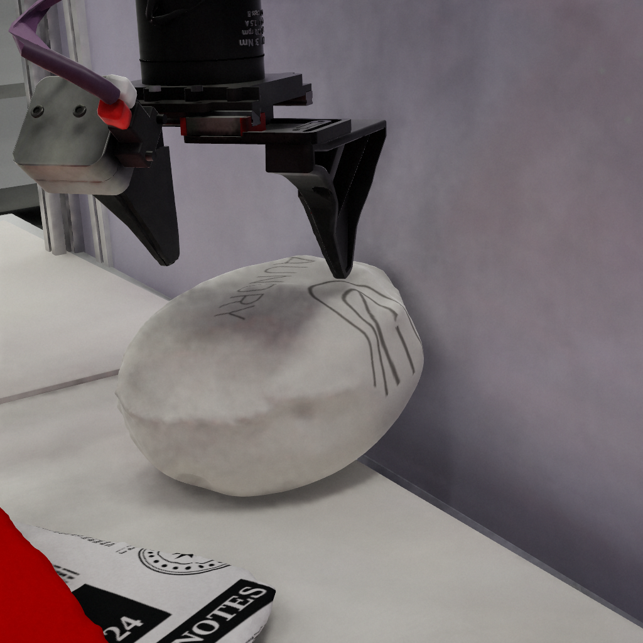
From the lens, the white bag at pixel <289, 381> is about 531mm away.
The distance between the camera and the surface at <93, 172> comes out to 439mm.
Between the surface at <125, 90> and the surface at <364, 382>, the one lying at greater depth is the surface at <364, 382>.
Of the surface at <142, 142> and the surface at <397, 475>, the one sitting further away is the surface at <397, 475>.
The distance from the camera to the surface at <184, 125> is 483mm.
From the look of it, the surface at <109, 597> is 463mm from the camera.
